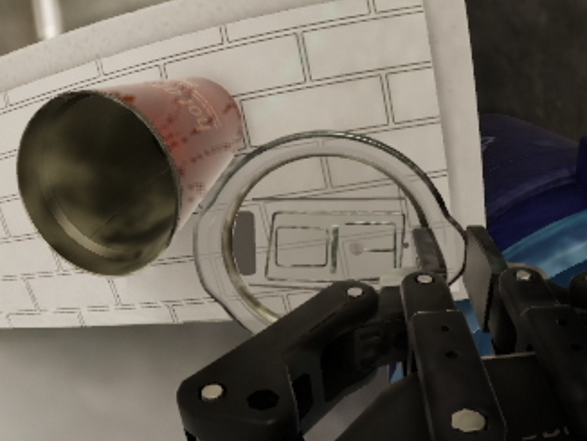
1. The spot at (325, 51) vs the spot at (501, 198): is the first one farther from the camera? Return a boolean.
False
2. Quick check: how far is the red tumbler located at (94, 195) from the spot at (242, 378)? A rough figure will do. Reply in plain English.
Around 8 inches, point to point.
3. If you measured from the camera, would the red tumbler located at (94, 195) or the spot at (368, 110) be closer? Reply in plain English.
The red tumbler located at (94, 195) sits closer.
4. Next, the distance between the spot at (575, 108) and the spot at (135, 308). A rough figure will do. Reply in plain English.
The distance is about 45 inches.
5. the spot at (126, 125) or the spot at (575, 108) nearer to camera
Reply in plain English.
The spot at (126, 125).
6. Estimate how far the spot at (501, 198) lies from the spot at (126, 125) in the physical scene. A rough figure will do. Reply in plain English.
Roughly 16 inches.
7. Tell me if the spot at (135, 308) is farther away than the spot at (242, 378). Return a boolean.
True
